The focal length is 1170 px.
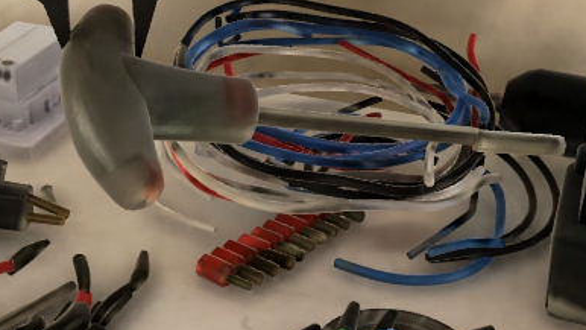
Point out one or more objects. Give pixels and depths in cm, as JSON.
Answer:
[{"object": "red connector strip", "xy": [233, 263], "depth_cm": 51.5}]

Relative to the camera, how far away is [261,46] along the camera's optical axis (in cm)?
61.5

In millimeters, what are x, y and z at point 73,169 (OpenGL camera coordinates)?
(-113, -2, -602)

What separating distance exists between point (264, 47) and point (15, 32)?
5.92 inches

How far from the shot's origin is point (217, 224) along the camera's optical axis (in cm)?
56.3

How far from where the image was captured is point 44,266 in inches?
20.32

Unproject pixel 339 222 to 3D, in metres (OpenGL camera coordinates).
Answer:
(0.022, -0.028, -0.561)

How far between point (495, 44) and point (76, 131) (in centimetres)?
42.6

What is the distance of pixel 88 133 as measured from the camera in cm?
32.1

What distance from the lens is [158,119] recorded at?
34.1 cm

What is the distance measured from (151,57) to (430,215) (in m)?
0.246

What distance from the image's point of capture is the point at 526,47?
70.3 centimetres

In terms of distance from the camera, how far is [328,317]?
500 mm

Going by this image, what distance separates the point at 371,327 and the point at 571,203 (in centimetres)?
12.2

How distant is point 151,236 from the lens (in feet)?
1.797
